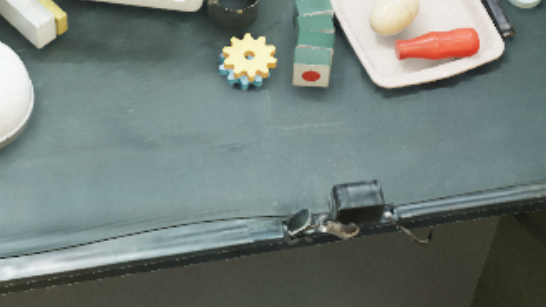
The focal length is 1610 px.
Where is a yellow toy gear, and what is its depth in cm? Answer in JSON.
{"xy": [258, 67], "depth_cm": 163.8}
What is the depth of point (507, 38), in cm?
168.4
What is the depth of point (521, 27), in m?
1.693
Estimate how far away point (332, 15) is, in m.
1.703
